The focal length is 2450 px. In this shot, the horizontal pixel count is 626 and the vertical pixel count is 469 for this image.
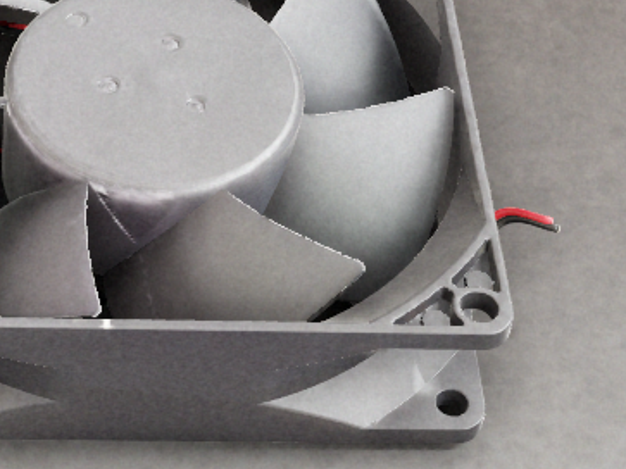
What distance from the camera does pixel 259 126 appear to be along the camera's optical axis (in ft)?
1.121

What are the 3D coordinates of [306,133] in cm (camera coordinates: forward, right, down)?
(34.6, -0.1, -1.4)

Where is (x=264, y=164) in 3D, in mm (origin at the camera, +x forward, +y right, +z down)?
(338, -7, -10)

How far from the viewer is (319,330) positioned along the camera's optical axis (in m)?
0.318

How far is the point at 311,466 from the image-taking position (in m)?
0.337

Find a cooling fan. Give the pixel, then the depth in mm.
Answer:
[304,183], 346 mm

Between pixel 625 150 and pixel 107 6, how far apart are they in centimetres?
8.6

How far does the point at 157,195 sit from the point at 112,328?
2.5 cm

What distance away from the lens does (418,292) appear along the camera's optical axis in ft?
1.065

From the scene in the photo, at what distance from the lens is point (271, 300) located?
0.330 metres

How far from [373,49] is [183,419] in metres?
0.070

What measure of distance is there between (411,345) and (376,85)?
5.9cm

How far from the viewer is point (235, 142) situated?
339mm

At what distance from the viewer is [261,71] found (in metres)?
0.349

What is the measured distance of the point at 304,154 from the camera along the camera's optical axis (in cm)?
34.6
